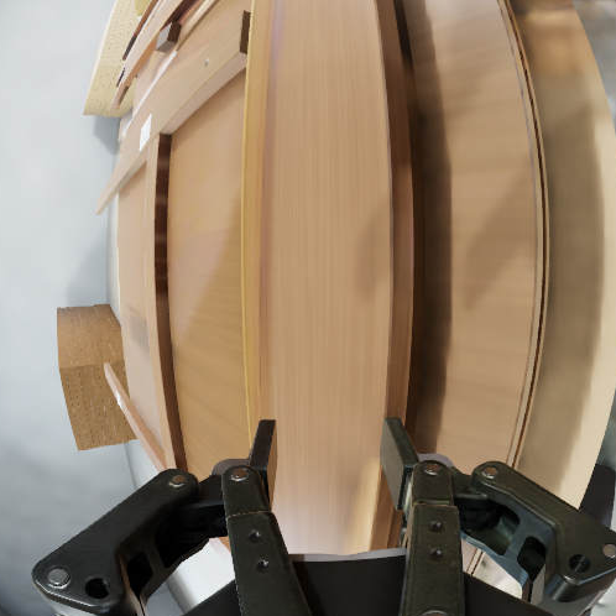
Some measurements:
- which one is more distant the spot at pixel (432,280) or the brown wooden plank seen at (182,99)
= brown wooden plank seen at (182,99)
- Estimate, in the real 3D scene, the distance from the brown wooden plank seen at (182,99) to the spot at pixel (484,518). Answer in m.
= 0.399
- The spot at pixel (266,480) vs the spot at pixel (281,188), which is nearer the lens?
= spot at pixel (266,480)
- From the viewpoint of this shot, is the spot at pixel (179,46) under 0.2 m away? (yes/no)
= No
